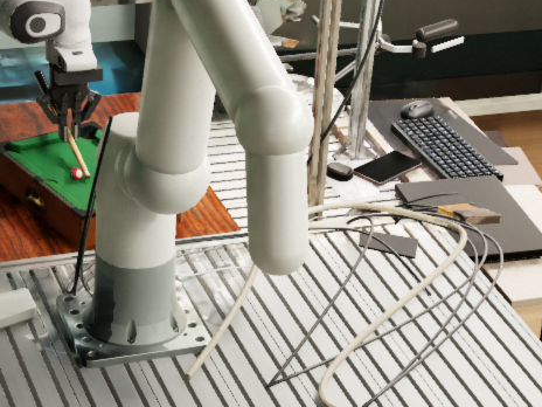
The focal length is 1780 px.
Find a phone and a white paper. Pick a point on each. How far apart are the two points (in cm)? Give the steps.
Phone: at (370, 173), depth ≈ 378.2 cm
White paper: at (344, 187), depth ≈ 372.9 cm
Offset across the image ≈ 6.1 cm
Depth offset = 378.2 − 372.9 = 5.3 cm
Straight-line distance = √(offset across the image² + depth offset²) = √(6.1² + 5.3²) = 8.1 cm
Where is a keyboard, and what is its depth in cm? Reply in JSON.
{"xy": [458, 156], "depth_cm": 389.7}
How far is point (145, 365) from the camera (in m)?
2.93
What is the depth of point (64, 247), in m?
3.40
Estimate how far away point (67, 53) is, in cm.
347.2
